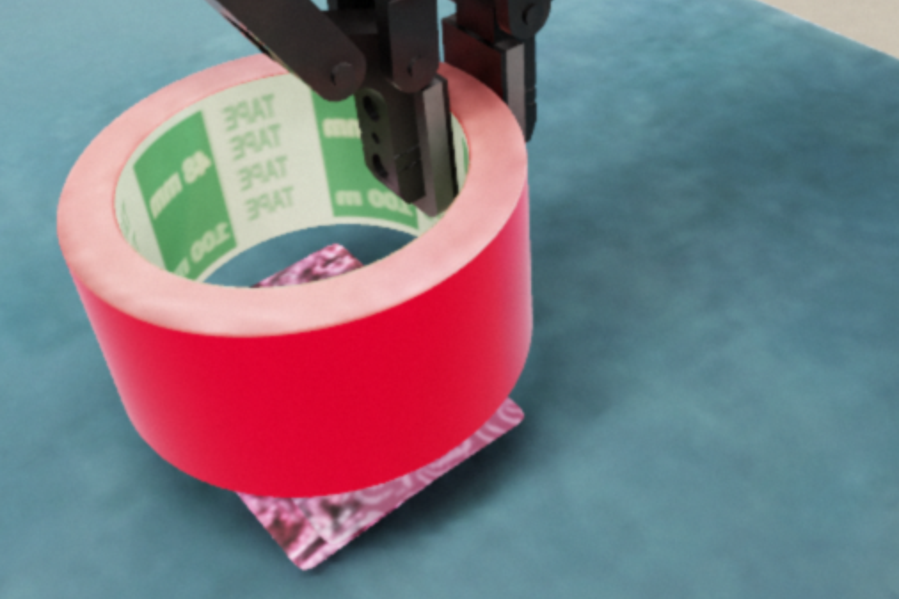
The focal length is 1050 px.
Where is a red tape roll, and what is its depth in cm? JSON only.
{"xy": [222, 164], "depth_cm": 26.3}
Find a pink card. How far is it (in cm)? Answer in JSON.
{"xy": [290, 532], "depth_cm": 23.6}
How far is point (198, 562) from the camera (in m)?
0.24
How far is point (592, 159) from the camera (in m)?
0.34
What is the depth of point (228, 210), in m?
0.27
